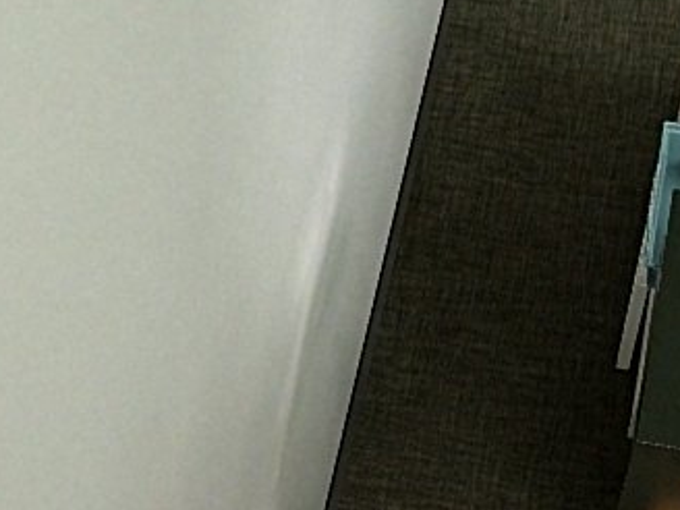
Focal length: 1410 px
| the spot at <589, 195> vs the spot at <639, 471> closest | spot at <639, 471> |
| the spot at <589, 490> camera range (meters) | 2.7 |
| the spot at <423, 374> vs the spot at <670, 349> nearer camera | spot at <670, 349> |
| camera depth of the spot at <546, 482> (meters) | 2.7 |
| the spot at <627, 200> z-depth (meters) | 3.0 |
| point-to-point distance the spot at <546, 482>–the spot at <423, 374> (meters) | 0.3 |
